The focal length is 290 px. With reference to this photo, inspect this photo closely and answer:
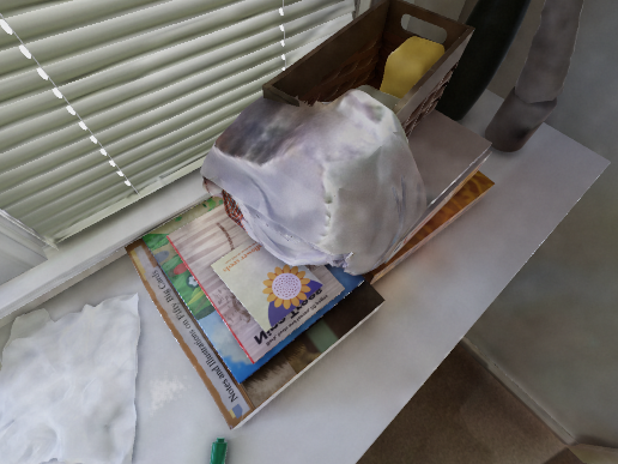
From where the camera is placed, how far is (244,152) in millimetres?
309

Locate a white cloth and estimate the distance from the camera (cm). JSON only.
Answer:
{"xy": [341, 162], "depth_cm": 26.6}

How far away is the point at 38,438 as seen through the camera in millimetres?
338

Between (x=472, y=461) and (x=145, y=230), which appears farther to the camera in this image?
(x=472, y=461)

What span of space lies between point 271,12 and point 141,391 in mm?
528

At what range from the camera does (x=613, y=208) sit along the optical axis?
0.66 metres

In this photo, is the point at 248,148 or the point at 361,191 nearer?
the point at 361,191

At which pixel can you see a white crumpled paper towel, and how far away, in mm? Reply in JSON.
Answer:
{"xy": [50, 405], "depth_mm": 351}

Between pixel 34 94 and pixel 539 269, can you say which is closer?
pixel 34 94

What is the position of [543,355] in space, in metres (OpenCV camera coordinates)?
(0.900, 0.477, 1.062)

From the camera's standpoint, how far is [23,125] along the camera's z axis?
30.4 centimetres

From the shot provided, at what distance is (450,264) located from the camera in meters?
0.48

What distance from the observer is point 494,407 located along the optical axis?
129.5cm

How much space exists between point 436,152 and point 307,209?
28.5cm

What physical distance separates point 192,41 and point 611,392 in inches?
58.69

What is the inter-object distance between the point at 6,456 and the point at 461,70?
915 mm

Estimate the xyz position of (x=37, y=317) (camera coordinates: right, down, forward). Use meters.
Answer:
(-0.391, 0.125, 0.418)

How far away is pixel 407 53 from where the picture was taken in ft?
1.34

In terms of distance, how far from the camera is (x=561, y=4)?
1.471 feet
